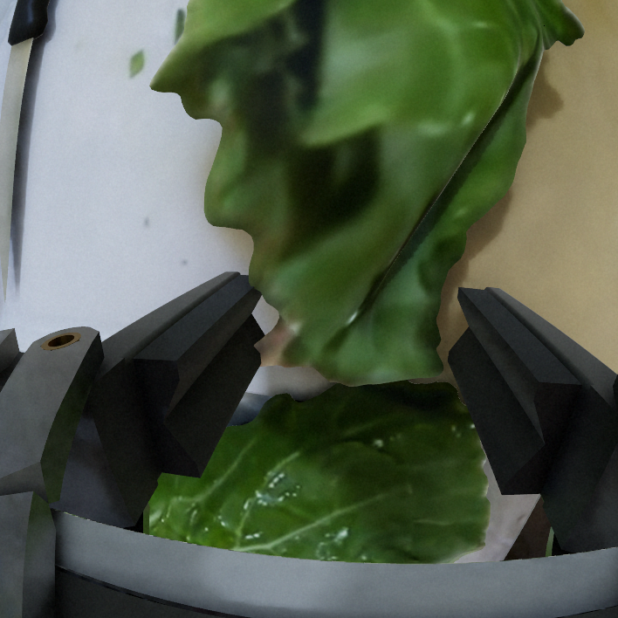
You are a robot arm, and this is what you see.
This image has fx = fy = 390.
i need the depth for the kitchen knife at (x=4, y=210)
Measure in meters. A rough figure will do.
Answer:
0.14 meters from the camera.
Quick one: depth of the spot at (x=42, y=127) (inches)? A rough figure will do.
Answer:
Around 5 inches.
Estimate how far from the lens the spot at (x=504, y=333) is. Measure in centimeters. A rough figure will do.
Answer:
That's 6 centimeters.
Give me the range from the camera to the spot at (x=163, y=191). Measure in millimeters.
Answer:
Estimated at 137 millimeters.
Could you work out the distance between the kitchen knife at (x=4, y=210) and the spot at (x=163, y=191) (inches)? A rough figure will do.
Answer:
Somewhere around 4 inches.
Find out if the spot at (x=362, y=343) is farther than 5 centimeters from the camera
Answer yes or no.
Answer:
Yes
